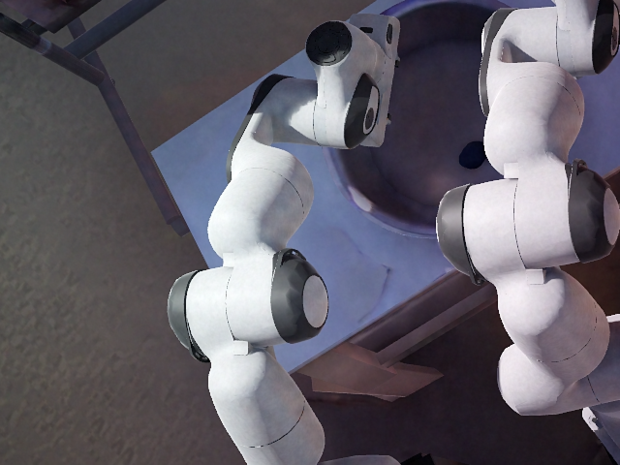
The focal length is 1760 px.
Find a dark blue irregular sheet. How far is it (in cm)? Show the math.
Location: (475, 158)
Edges: (472, 141), (472, 168)
Apparent span = 168 - 141 = 27 px
True span ~ 4.3 cm
Depth = focal length * true span / apparent span = 1760 * 4.3 / 27 = 280.3 cm
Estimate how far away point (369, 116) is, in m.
2.550
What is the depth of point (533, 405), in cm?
233.1
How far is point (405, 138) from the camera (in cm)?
285.8
